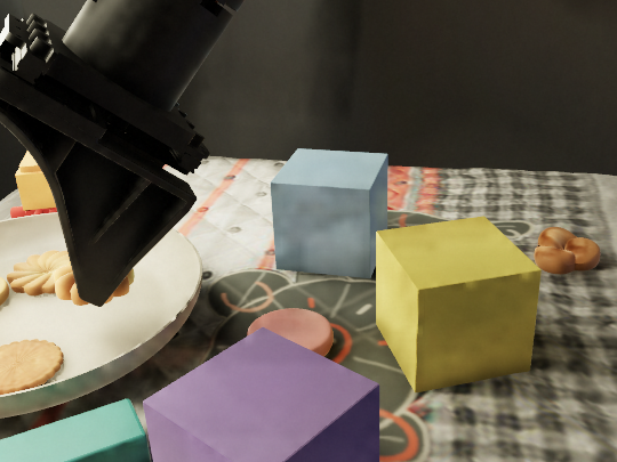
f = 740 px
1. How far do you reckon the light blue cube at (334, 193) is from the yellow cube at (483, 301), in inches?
approximately 5.0 inches
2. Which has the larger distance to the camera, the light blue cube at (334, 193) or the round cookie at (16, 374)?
the light blue cube
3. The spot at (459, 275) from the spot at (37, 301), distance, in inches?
approximately 9.8 inches
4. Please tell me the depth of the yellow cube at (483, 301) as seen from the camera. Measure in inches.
approximately 13.2 inches
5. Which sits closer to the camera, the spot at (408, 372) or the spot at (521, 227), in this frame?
the spot at (408, 372)
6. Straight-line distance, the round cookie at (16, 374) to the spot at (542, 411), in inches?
approximately 9.9 inches
